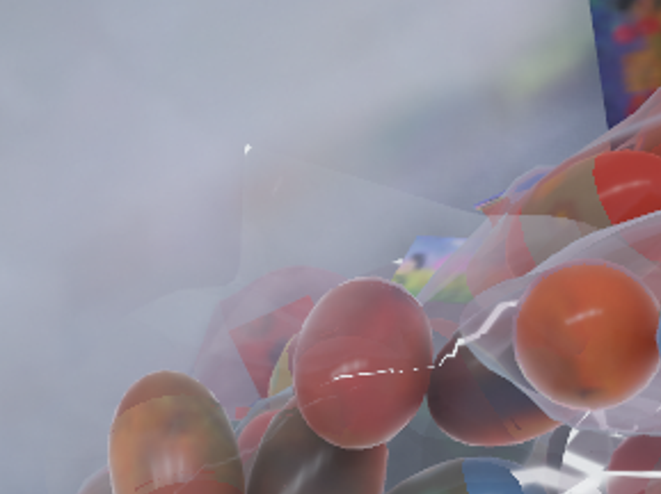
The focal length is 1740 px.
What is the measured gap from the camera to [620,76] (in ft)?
1.382

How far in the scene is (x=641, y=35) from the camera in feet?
1.382

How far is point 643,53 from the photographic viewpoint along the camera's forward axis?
0.420 metres

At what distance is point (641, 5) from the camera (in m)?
0.422

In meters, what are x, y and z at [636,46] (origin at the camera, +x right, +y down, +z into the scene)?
(0.073, -0.048, 0.421)

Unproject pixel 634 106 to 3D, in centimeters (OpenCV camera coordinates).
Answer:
(7.2, -3.4, 41.9)

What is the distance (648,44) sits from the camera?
420mm

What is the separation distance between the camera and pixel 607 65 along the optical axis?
42.3cm

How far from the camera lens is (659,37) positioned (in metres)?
0.420

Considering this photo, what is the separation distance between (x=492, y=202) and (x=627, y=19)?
0.184 ft

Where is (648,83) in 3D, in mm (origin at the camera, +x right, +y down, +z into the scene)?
(76, -39, 419)

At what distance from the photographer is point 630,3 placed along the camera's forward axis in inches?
16.67

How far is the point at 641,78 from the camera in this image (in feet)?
1.377
